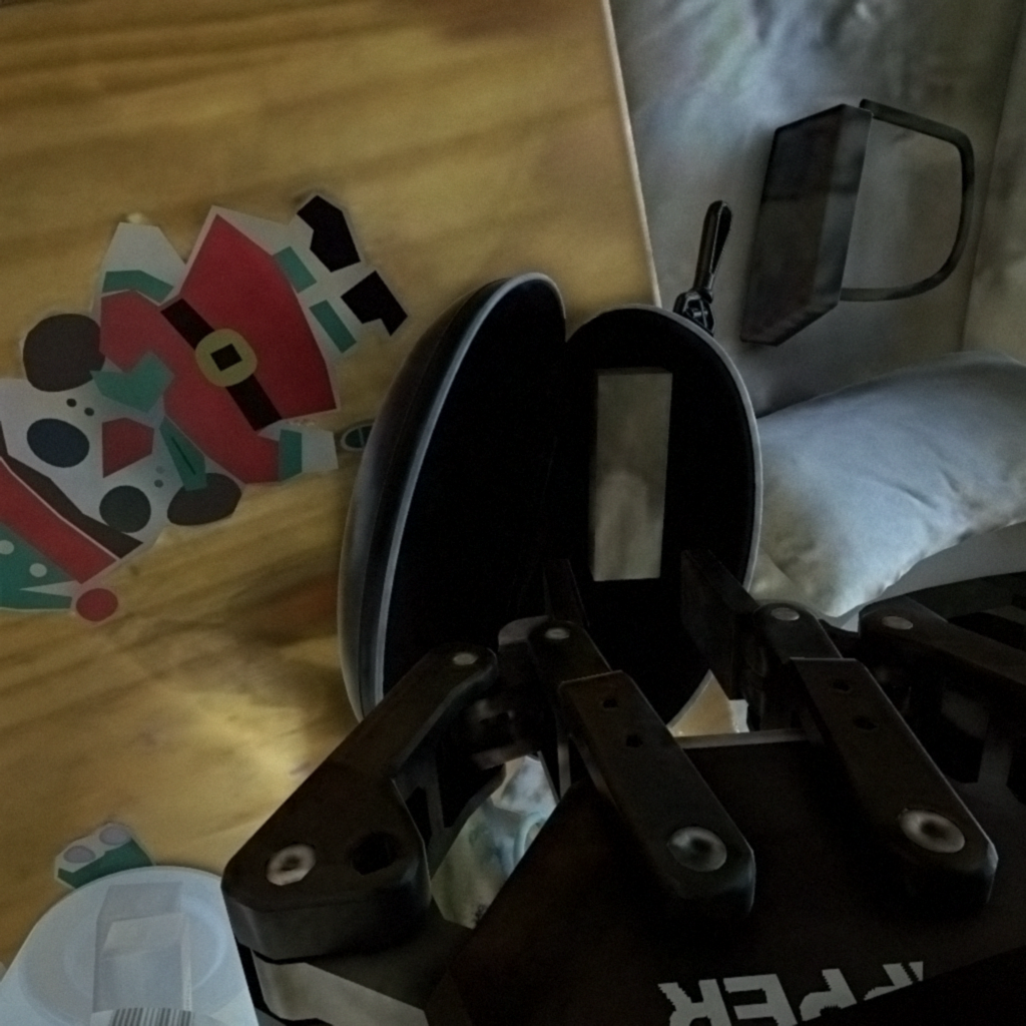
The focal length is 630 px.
Operator: Can you estimate how wide the wooden block actually is?
(A) 93mm
(B) 27mm
(C) 50mm
Robot: B
Operator: Longest side of the wooden block — how long?
(A) 76mm
(B) 47mm
Robot: A
Operator: Work out how far the wooden block is from the camera's viewpoint.
(A) 117mm
(B) 229mm
Robot: B
